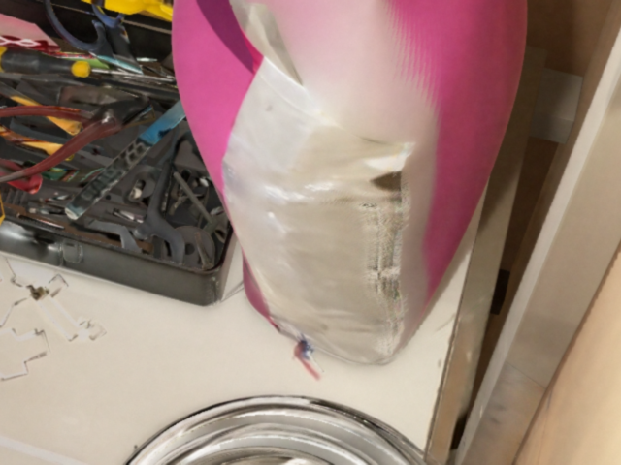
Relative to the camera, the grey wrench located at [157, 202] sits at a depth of 1.9 m.
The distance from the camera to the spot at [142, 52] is 2.0 m.
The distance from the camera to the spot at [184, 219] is 1.9 m.
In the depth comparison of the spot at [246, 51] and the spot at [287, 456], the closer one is the spot at [246, 51].
